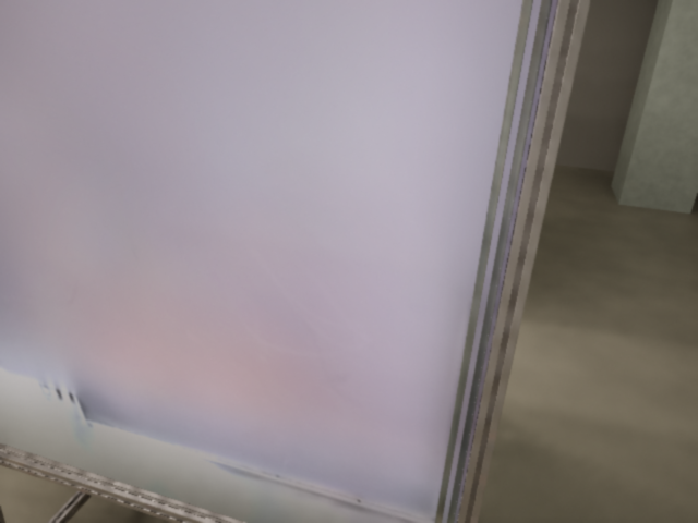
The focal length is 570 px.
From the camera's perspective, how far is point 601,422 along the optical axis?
7.546 feet

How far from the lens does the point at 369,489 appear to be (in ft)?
3.210

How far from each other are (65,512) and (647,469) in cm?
193.4

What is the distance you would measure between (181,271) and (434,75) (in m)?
0.496

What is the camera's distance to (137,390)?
3.466 feet

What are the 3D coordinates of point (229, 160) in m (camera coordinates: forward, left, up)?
(0.803, 0.168, 0.142)

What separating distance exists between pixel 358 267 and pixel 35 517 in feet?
5.190

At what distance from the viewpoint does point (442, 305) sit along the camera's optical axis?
0.793m

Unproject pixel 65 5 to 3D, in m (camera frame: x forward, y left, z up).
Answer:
(0.785, 0.388, 0.350)

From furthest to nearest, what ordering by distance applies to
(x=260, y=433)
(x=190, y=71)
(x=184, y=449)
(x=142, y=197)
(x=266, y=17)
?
(x=184, y=449), (x=260, y=433), (x=142, y=197), (x=190, y=71), (x=266, y=17)

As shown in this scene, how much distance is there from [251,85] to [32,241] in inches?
20.41

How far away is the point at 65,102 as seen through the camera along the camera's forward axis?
2.785 ft

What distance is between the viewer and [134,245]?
919mm

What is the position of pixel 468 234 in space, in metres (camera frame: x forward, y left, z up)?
(0.739, -0.154, 0.034)

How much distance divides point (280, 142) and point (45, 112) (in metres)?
0.388

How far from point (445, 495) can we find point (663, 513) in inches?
54.87

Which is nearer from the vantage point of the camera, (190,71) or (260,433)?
(190,71)

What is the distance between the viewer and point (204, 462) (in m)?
1.081

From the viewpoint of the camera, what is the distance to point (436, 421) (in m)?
0.876

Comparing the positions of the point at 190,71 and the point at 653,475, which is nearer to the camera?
the point at 190,71

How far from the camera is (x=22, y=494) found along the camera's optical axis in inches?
72.68

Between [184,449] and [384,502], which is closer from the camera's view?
[384,502]

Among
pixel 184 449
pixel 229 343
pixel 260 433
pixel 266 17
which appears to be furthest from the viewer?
pixel 184 449
